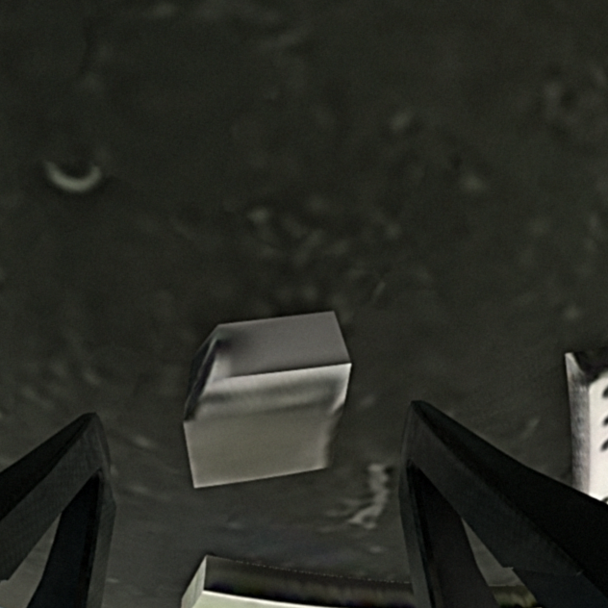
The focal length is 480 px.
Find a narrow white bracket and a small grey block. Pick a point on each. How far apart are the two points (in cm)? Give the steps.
Narrow white bracket: at (605, 386), depth ≈ 10.1 cm
Small grey block: at (273, 367), depth ≈ 9.1 cm
Offset across the image ≈ 9.2 cm
Depth offset = 10.1 - 9.1 = 1.0 cm
Straight-line distance = √(offset across the image² + depth offset²) = √(9.2² + 1.0²) = 9.3 cm
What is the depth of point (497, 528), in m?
0.053
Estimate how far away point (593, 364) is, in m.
0.105
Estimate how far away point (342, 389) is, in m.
0.091
